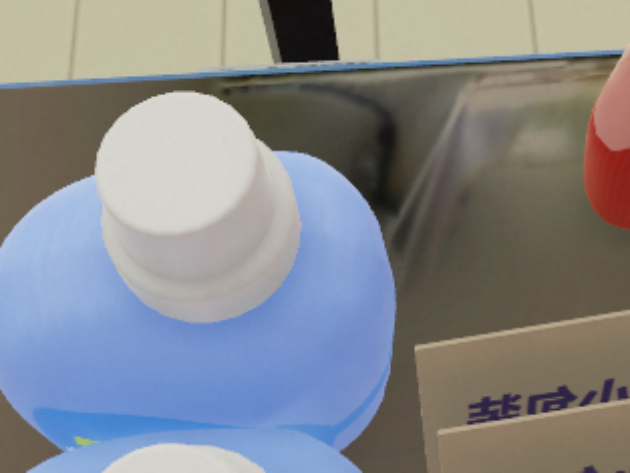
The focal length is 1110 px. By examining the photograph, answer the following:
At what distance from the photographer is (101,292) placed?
12.21 inches

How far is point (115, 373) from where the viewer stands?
0.315 metres

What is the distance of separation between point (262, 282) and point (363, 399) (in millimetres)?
88

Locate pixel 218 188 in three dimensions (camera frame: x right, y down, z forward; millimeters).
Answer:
(-23, -11, 264)

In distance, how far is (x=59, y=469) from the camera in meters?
0.308

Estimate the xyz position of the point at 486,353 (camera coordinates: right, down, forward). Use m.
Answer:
(0.039, 0.027, 0.253)

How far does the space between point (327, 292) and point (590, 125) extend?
0.479ft

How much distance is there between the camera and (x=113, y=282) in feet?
1.016

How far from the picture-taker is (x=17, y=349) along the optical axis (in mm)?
329

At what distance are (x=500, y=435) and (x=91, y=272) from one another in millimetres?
128

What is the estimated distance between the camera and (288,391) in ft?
1.035

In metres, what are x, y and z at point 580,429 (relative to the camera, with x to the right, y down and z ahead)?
(0.059, 0.043, 0.246)

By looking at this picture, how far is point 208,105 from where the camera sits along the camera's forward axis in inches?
10.76

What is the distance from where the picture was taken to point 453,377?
10.21 inches

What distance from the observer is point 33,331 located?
0.323m
